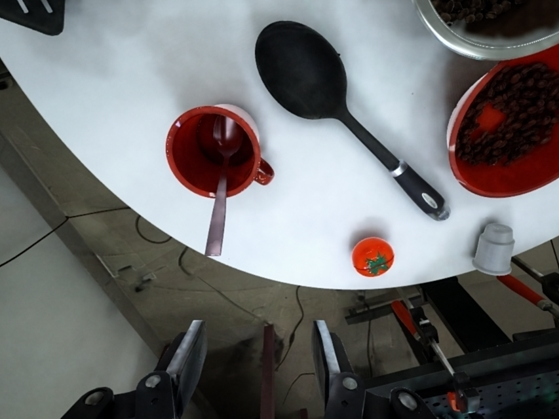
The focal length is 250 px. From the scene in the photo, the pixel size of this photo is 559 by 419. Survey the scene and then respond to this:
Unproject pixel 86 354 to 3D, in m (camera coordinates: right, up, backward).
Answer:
(-0.889, -0.670, -1.122)

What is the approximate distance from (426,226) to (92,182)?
1297 millimetres

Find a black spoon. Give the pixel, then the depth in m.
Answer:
[310, 76], 0.280 m

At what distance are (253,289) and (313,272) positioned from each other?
1090mm

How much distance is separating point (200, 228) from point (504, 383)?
49.2cm

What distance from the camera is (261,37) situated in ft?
0.754

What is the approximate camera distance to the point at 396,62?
0.279m

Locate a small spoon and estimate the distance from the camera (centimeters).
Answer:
[225,139], 29.4 centimeters

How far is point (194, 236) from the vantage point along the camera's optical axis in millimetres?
380

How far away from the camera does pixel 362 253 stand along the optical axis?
0.359 meters

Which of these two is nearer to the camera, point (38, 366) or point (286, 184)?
point (286, 184)

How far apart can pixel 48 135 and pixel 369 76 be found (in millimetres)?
1281

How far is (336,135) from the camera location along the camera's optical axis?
0.315 meters

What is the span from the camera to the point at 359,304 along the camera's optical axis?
150.3 cm

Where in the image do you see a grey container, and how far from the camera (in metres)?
[489, 260], 0.372 metres

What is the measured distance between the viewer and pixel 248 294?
1.447m

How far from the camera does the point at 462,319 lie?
48.6 centimetres

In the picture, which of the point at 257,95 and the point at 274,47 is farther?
the point at 257,95

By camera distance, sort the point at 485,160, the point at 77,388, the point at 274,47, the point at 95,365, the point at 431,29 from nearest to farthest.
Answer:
the point at 431,29 < the point at 274,47 < the point at 485,160 < the point at 77,388 < the point at 95,365

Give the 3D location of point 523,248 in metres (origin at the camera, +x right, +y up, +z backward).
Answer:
(0.390, -0.063, -0.406)
